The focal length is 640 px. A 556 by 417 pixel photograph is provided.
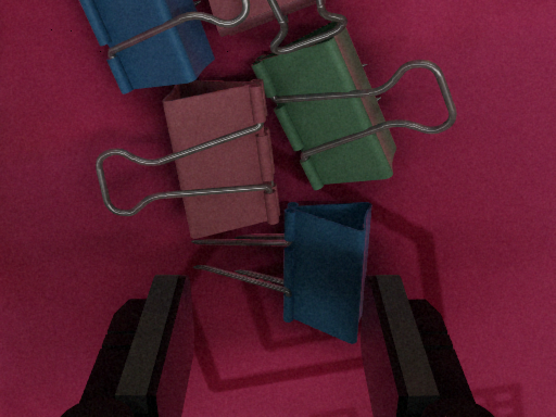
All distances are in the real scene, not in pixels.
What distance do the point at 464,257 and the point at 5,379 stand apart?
0.131 m

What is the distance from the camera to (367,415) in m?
0.186

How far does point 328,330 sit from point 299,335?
0.017m

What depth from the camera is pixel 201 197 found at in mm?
136

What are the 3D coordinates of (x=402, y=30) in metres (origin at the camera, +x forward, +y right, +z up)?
(0.133, 0.026, 0.037)

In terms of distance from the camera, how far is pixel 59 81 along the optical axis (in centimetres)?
13.9

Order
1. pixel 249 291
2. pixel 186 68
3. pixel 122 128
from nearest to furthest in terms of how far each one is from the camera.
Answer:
1. pixel 186 68
2. pixel 122 128
3. pixel 249 291

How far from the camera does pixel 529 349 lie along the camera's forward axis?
0.173m

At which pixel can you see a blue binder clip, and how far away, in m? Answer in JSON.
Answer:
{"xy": [328, 234], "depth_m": 0.145}

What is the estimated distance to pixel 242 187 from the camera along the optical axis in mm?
137

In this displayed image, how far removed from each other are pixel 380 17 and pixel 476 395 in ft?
0.365

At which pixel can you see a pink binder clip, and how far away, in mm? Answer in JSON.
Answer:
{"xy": [225, 134], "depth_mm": 131}

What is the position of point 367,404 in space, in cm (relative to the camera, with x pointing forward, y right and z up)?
(18.4, 2.6, -5.7)

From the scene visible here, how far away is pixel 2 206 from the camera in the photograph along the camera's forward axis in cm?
15.4

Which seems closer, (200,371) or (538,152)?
(538,152)

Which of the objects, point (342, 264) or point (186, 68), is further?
point (342, 264)

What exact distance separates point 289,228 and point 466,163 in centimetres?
4.4

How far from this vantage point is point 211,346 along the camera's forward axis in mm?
174

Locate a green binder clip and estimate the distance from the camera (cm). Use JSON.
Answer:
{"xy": [310, 85], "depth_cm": 12.9}

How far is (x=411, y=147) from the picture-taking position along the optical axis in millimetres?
146
